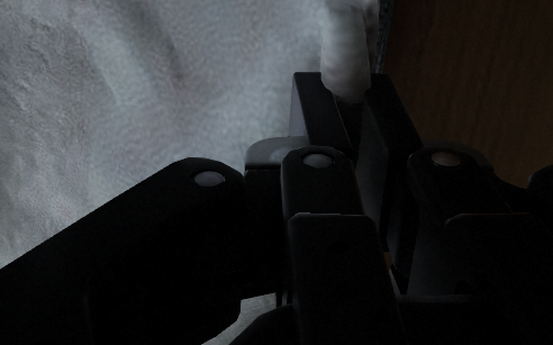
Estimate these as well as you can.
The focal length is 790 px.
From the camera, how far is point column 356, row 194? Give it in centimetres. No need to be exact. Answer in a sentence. I'd estimate 12 cm.
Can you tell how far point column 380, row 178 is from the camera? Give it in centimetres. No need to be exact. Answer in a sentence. That's 14 cm.
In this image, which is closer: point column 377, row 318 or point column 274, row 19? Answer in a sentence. Point column 377, row 318 is closer to the camera.
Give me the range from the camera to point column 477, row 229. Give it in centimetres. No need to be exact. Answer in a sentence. Its depth is about 11 cm.
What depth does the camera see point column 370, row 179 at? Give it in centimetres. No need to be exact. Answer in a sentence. I'd estimate 15 cm.
